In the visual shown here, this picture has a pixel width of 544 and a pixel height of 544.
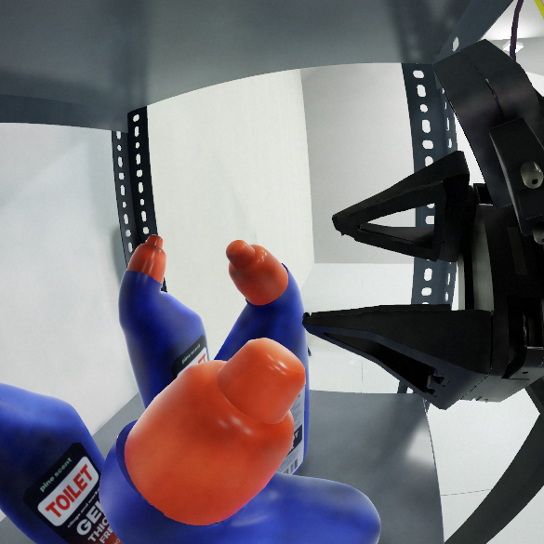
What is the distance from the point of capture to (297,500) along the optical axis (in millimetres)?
64

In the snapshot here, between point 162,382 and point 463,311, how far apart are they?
0.710 feet

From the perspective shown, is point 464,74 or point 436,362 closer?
point 464,74

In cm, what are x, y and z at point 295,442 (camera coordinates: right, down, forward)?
(2.0, 13.9, 20.7)

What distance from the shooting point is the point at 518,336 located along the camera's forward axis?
0.069m

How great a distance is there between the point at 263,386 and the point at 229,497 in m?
0.023

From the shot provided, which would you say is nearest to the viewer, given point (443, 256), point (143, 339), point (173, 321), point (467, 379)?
point (467, 379)

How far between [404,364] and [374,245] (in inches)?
2.88

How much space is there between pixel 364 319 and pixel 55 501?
0.649 ft

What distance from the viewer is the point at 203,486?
1.55 inches

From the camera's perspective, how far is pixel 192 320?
0.247 meters

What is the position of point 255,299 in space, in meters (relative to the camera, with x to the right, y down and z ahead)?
(-0.010, 0.017, 0.174)

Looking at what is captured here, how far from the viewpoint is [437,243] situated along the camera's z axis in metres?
0.143

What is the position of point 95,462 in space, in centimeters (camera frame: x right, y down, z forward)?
(-11.7, 12.9, 13.7)

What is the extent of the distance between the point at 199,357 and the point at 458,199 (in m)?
0.240

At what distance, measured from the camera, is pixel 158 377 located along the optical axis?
0.686ft

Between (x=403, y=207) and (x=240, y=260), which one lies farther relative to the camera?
(x=240, y=260)

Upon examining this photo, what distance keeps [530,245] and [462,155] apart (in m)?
0.060

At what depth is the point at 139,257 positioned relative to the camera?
0.206 m

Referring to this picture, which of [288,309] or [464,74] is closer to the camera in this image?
[464,74]

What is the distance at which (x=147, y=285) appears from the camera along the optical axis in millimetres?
201

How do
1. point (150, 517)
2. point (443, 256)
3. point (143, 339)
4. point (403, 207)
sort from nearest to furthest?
point (150, 517) → point (403, 207) → point (443, 256) → point (143, 339)

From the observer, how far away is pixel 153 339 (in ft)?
0.669
